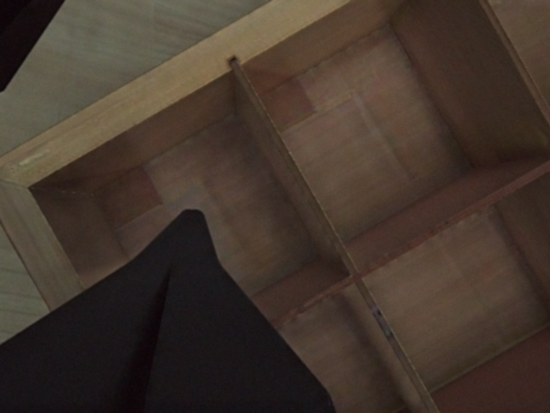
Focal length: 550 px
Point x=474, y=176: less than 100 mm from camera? No.
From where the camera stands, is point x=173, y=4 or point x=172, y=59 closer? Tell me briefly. Should be point x=172, y=59.
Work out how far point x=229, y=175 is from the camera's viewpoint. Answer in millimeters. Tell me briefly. Point x=229, y=175 sits about 221 mm away.
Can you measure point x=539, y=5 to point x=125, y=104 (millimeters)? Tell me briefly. About 172 mm, straight-line.
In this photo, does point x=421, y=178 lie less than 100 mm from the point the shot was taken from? No.
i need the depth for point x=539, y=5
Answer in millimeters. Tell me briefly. Approximately 227 mm.
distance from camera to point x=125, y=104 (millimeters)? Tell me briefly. Maybe 154 mm.
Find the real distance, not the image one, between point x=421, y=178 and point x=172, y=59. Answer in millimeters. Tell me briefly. About 115 mm, straight-line.
